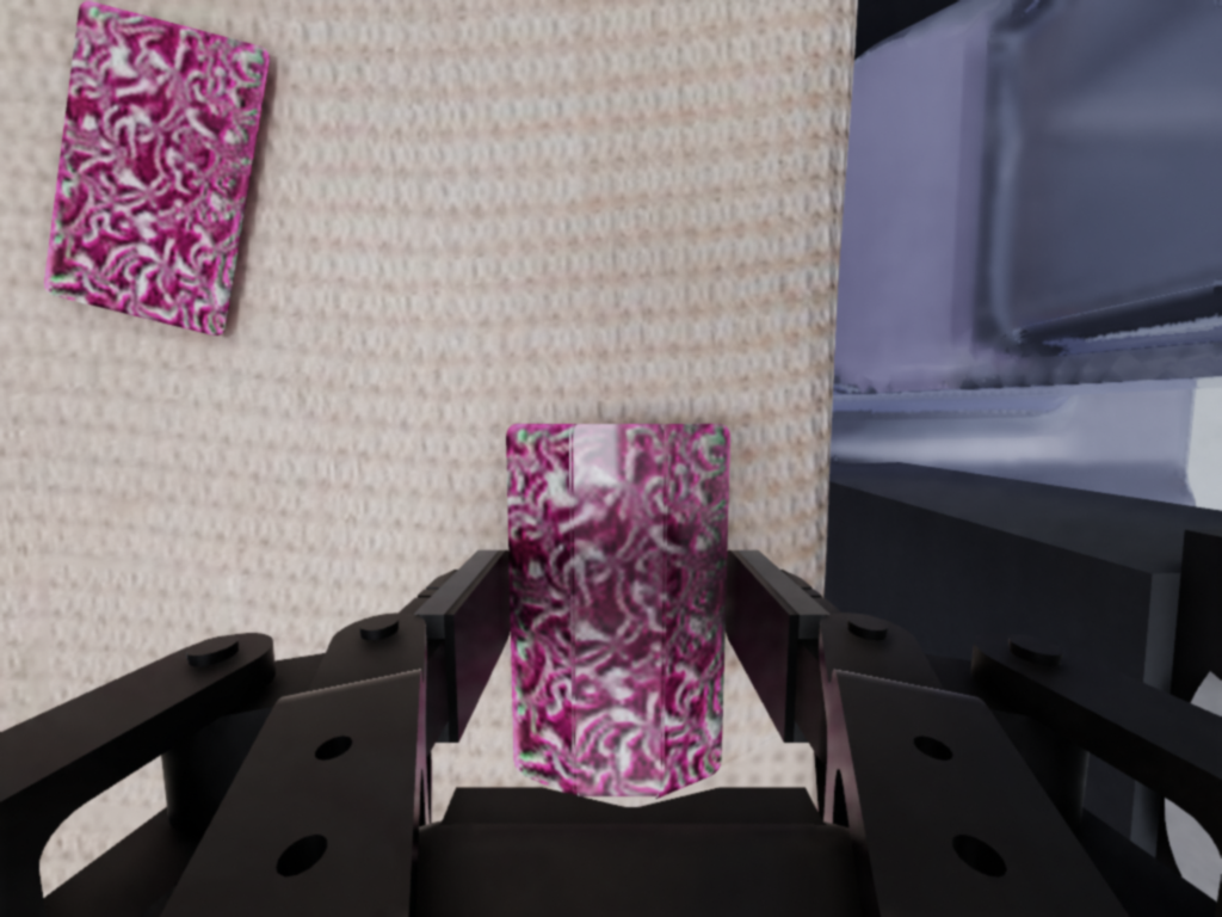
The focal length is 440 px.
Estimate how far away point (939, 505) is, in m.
0.267
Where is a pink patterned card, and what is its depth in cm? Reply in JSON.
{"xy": [635, 650], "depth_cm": 9.9}
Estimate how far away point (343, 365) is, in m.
0.142
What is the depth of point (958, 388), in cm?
29.9
